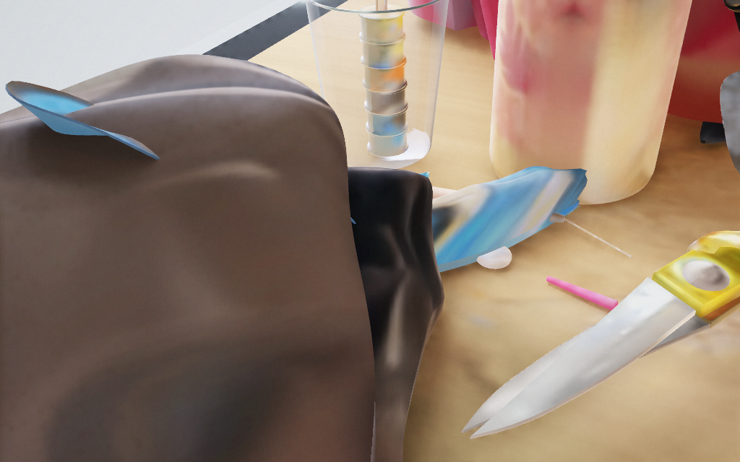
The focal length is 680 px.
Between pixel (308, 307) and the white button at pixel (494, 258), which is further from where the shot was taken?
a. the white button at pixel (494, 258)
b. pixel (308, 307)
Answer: a. the white button at pixel (494, 258)
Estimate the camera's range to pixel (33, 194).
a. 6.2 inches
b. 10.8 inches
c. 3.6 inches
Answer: a. 6.2 inches
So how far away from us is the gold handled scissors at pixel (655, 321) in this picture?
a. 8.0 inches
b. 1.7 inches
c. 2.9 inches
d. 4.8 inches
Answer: a. 8.0 inches
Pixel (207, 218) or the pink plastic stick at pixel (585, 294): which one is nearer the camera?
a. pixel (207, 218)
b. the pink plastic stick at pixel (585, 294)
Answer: a. pixel (207, 218)
